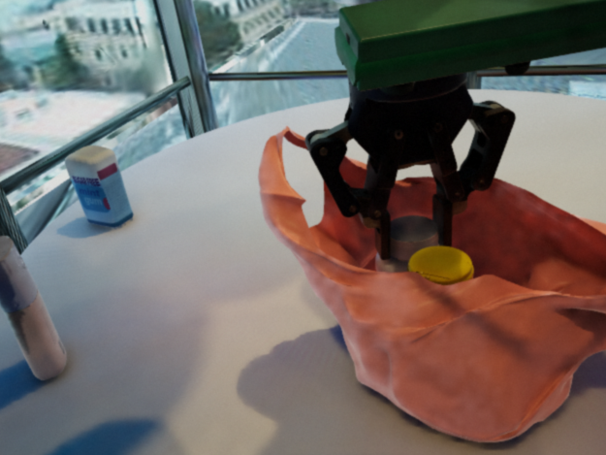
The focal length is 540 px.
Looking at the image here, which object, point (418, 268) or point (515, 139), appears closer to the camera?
point (418, 268)

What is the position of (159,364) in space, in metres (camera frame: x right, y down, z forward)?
(-0.121, 0.116, 0.456)

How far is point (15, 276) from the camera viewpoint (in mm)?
410

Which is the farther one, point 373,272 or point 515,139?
point 515,139

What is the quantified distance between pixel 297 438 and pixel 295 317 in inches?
5.12

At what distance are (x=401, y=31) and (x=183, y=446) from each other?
30.8 centimetres

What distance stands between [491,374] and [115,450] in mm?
263

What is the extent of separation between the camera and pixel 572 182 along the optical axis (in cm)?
63.2

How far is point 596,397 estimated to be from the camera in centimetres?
37.0

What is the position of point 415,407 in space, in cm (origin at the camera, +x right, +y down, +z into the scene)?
(7.2, 11.5, 34.4)

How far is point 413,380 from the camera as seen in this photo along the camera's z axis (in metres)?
0.331

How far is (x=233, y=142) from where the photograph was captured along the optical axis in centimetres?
90.2

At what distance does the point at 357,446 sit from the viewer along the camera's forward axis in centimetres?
36.1

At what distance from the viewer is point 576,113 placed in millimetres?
811

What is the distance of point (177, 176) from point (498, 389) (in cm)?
60.1

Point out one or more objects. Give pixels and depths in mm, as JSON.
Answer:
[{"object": "deodorant bottle", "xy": [31, 330], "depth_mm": 431}]

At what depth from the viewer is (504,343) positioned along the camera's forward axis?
31.0 centimetres

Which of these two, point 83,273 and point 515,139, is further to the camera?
point 515,139
